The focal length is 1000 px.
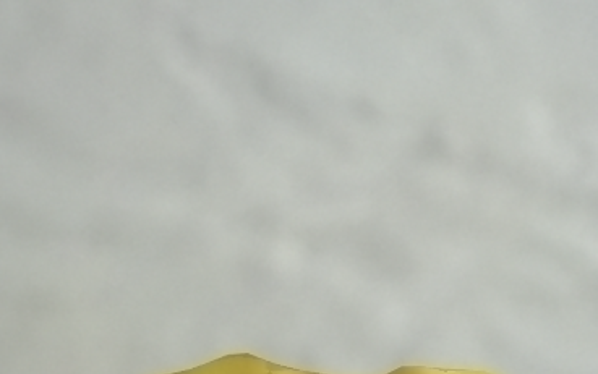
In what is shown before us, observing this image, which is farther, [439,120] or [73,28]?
[73,28]

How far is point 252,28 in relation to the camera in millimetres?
476

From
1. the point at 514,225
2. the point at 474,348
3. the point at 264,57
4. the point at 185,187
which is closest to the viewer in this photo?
the point at 474,348

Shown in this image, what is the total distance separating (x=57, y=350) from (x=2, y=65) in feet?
0.511

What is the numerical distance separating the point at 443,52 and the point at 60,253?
0.190 metres

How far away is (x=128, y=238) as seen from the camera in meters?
0.416

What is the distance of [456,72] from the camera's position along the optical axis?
17.66 inches

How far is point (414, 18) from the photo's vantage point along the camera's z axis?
1.538ft

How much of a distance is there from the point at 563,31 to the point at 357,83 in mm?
97

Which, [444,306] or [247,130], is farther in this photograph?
[247,130]

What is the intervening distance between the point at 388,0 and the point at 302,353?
18.5 centimetres

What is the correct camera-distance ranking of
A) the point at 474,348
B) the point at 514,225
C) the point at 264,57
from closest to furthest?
the point at 474,348 → the point at 514,225 → the point at 264,57

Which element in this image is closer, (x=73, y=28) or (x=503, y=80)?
(x=503, y=80)

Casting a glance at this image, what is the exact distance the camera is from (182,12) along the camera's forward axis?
1.595 feet

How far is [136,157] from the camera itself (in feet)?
1.444

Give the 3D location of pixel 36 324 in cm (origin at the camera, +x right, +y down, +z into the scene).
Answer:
(-10.4, 5.5, 39.9)

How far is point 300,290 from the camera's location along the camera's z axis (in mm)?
395

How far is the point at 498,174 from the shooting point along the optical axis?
0.415 meters

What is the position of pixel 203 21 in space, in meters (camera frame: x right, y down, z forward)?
(-0.045, -0.078, 0.481)

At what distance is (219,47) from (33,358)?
16.8 cm

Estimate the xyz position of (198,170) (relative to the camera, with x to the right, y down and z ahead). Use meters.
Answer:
(-0.043, -0.007, 0.433)

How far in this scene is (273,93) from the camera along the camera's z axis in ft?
1.483

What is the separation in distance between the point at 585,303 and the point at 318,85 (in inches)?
6.06
